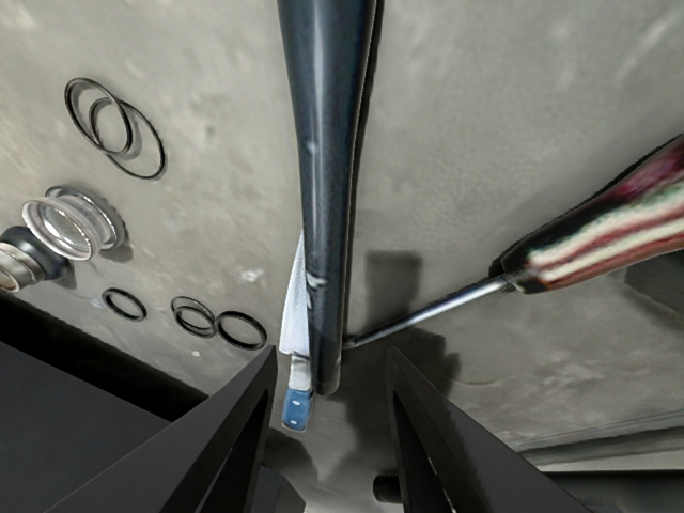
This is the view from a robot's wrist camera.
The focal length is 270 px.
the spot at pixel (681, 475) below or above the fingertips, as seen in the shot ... below
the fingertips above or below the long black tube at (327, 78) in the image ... below
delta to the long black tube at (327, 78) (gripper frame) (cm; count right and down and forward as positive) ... (0.0, -9.5, 1.6)
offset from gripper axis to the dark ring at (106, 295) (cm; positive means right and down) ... (-18.9, 4.3)
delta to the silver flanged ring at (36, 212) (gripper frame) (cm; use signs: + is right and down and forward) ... (-17.8, -3.7, 8.1)
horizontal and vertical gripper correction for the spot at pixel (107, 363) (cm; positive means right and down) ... (-27.3, 17.0)
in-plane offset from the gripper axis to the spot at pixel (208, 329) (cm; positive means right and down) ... (-10.5, 6.9)
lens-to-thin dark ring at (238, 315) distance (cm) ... 20.1
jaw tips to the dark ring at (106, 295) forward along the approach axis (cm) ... 11.3
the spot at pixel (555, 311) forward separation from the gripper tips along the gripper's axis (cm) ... 3.8
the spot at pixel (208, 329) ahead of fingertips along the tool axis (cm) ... 10.0
